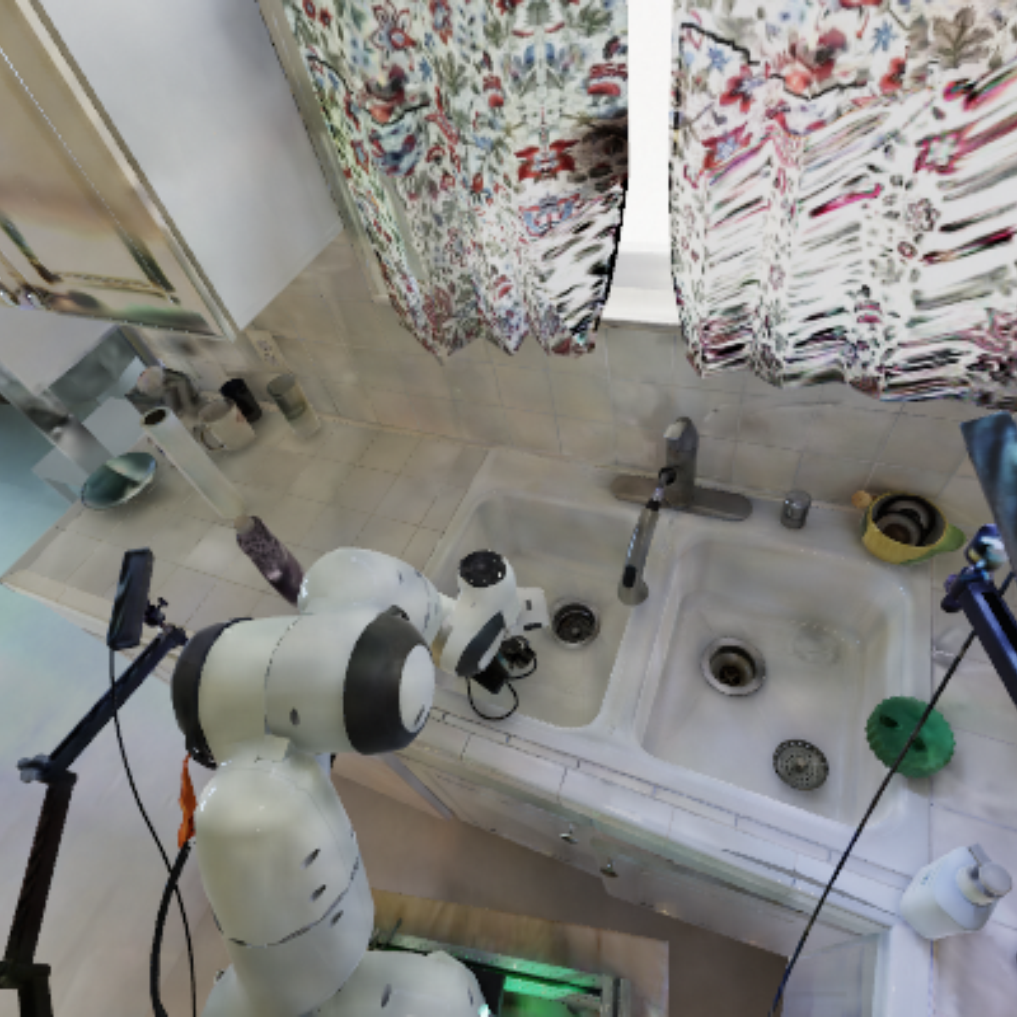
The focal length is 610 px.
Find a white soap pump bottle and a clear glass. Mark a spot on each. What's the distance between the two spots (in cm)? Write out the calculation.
White soap pump bottle: at (952, 911), depth ≈ 61.6 cm
Clear glass: at (288, 400), depth ≈ 135.6 cm
Gap across the image ≈ 115.7 cm
Depth gap = 135.6 − 61.6 = 74.0 cm
Straight-line distance = √(gap across the image² + depth gap²) = √(115.7² + 74.0²) = 137.3 cm
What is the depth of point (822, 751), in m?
1.03
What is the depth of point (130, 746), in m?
2.02
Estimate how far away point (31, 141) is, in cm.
68.5
